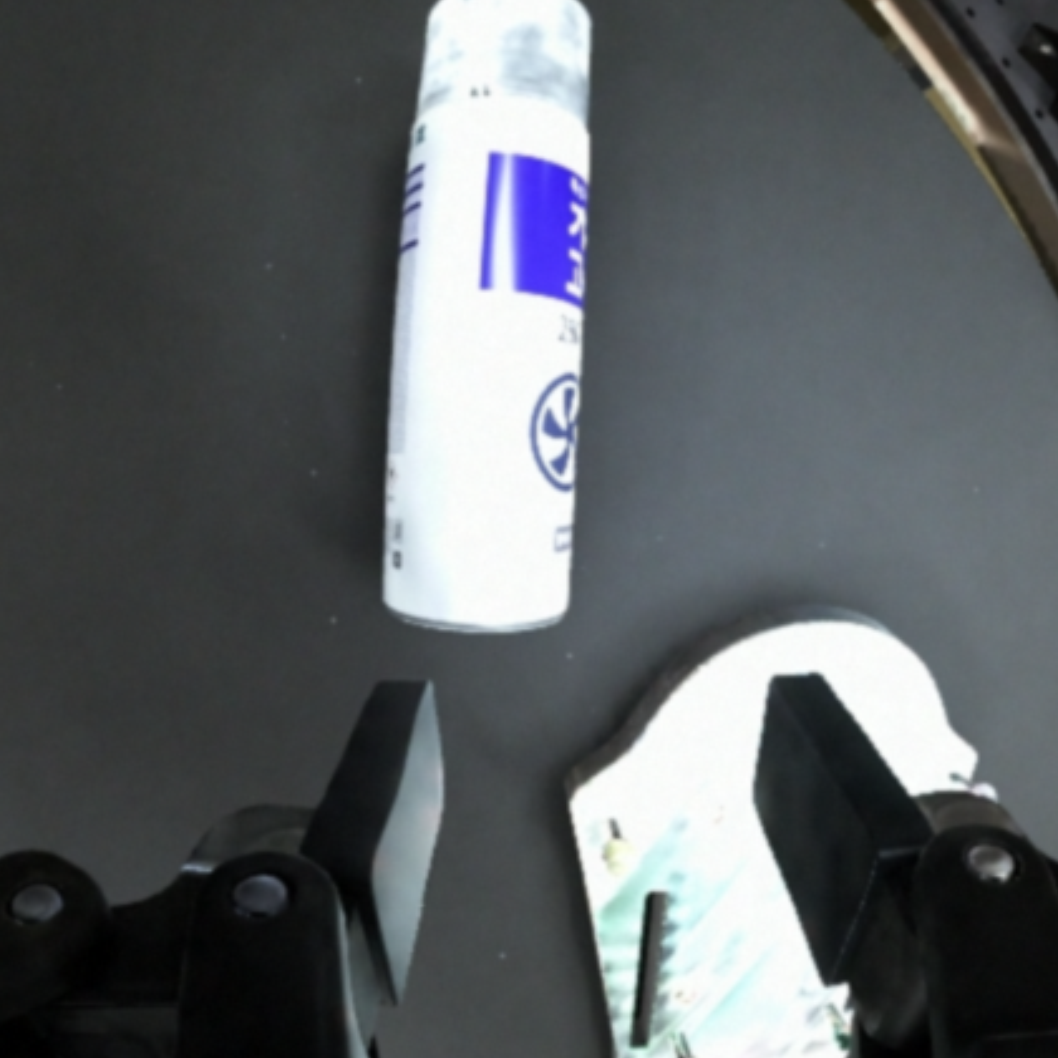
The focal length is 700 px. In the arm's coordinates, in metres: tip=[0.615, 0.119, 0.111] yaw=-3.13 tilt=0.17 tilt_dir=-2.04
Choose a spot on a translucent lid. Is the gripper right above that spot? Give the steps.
Translucent lid: at (530, 61)
Where the gripper would land: (535, 581)
Error right in the image ≈ -0.002 m
Error up in the image ≈ 0.160 m
Image right, in the arm's axes = (cos(yaw), sin(yaw)) = (cos(-3.13), sin(-3.13)) = (-1.000, -0.012)
Image up, in the arm's axes = (-sin(yaw), cos(yaw)) = (0.012, -1.000)
Move = error right · image right + error up · image up = -0.002 · (-1.000, -0.012) + 0.160 · (0.012, -1.000) = (0.004, -0.160) m
New position = tip + move = (0.615, 0.119) + (0.004, -0.160) = (0.619, -0.041) m
Distance to move = √(0.004² + (-0.160)²) = 0.160 m
Lined up (within 0.02 m)? 0.160 ≥ 0.02, so no
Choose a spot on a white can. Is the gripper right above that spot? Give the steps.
White can: at (472, 217)
Where the gripper would land: (535, 581)
Error right in the image ≈ -0.019 m
Error up in the image ≈ 0.105 m
Image right, in the arm's axes = (cos(yaw), sin(yaw)) = (cos(-3.13), sin(-3.13)) = (-1.000, -0.012)
Image up, in the arm's axes = (-sin(yaw), cos(yaw)) = (0.012, -1.000)
Move = error right · image right + error up · image up = -0.019 · (-1.000, -0.012) + 0.105 · (0.012, -1.000) = (0.020, -0.105) m
New position = tip + move = (0.615, 0.119) + (0.020, -0.105) = (0.635, 0.014) m
Distance to move = √(0.020² + (-0.105)²) = 0.107 m
Lined up (within 0.02 m)? 0.107 ≥ 0.02, so no
